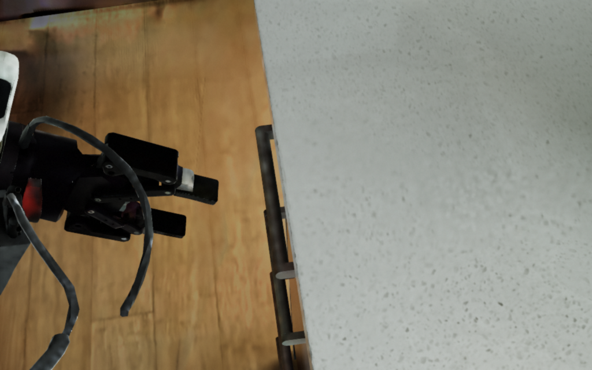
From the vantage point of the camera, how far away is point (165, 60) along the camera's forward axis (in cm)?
196.1

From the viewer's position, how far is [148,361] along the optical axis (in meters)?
1.47

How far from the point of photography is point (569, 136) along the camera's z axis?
2.059 ft

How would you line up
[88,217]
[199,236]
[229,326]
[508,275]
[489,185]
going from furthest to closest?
[199,236]
[229,326]
[88,217]
[489,185]
[508,275]

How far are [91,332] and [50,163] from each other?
103.8 centimetres

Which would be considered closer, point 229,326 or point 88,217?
point 88,217

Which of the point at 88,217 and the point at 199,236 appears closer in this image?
the point at 88,217

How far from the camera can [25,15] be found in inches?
77.52

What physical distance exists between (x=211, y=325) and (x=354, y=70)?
95.7 centimetres

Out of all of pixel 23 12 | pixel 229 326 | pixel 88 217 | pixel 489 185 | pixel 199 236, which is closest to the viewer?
pixel 489 185

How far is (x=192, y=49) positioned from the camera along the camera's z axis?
78.05 inches

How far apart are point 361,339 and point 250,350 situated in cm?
99.3

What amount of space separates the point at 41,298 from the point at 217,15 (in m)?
0.95

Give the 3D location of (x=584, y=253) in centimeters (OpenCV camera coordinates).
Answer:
(22.6, 5.4, 56.1)

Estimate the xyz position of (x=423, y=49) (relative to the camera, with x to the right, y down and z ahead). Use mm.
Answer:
(123, -131, 692)

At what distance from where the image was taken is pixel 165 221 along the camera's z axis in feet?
2.17

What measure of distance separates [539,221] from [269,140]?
279 mm

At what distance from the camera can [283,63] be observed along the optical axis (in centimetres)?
68.5

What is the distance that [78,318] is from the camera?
152.8 cm

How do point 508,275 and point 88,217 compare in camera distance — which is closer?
point 508,275

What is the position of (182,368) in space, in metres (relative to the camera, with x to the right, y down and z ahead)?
(-0.230, 0.374, 1.460)

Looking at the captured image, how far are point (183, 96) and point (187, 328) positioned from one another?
656 mm

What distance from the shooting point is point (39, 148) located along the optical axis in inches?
21.83
